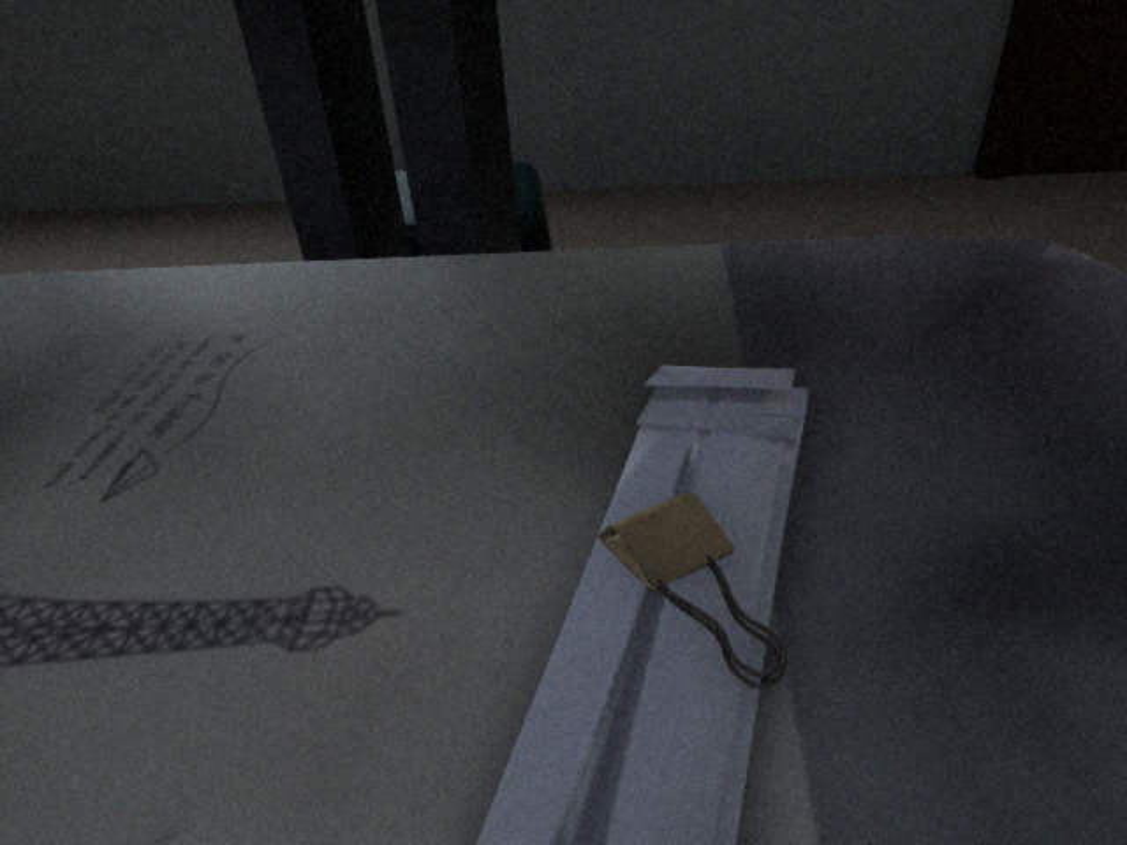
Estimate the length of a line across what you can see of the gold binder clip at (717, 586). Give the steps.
Real span ≈ 5.4 cm
Edges: (641, 510), (786, 656)
Apparent span = √((786 − 641)² + (656 − 510)²) = 206 px
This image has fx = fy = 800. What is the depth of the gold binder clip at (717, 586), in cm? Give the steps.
Distance = focal length × real span / apparent span = 800 × 5.4 / 206 = 21.0 cm
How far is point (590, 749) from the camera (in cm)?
17.7
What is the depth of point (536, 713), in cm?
18.3
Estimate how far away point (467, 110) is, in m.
0.486
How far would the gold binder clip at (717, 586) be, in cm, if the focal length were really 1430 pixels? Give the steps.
Distance = focal length × real span / apparent span = 1430 × 5.4 / 206 = 37.5 cm
